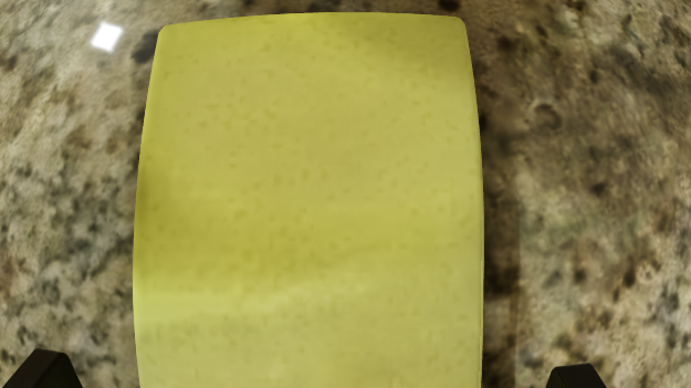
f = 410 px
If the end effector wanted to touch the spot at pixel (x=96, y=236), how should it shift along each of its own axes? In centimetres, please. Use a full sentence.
Using the gripper's own axes, the move from the fingertips to the spot at pixel (x=96, y=236) is 5.5 centimetres to the left, 1.9 centimetres up and 2.1 centimetres forward.

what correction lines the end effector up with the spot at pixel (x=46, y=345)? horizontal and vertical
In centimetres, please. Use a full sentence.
The planar move that aligns the end effector with the spot at pixel (x=46, y=345) is 7.3 centimetres to the left and 0.8 centimetres down.

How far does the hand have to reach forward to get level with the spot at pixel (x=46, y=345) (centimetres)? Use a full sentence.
Moving straight along its axis, the tool tip reaches the level of the spot at pixel (x=46, y=345) after 0.7 centimetres.

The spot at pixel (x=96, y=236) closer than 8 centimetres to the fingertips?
yes

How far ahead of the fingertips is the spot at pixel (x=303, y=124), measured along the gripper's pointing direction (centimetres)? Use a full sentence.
Along the gripper's pointing direction, the spot at pixel (x=303, y=124) lies ahead of the fingertips by 1.3 centimetres.

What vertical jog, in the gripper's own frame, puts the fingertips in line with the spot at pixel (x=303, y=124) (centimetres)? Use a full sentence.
Viewed through the wrist-mounted camera, the spot at pixel (x=303, y=124) is displaced vertically from the gripper's boresight by 4.5 centimetres up.

